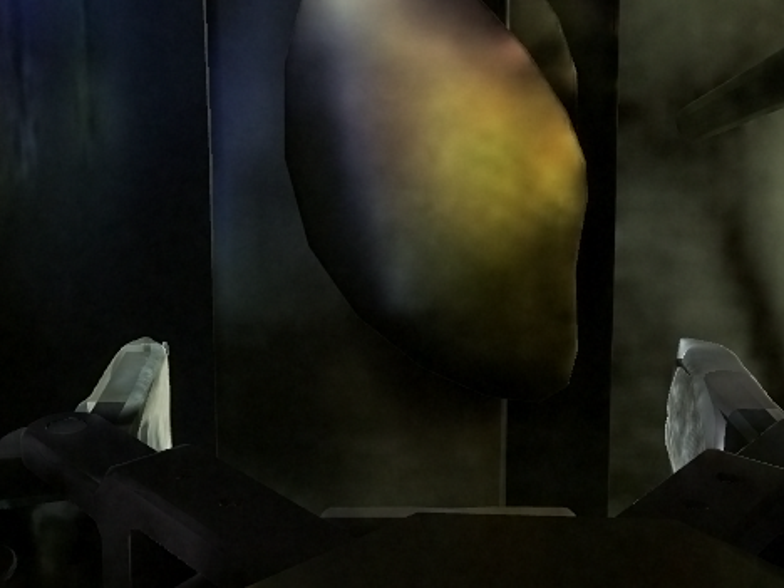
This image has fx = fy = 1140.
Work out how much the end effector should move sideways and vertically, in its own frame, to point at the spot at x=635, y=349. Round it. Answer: Right: 7 centimeters; down: 3 centimeters
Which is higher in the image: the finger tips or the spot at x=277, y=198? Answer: The spot at x=277, y=198
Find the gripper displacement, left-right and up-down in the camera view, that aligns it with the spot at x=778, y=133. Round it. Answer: Right: 10 centimeters; up: 3 centimeters
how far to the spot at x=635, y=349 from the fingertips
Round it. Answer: Around 13 centimeters
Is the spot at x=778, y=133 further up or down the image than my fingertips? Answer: Up
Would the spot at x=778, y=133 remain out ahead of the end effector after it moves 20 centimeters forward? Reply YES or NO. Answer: NO
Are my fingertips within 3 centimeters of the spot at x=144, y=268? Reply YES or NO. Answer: NO
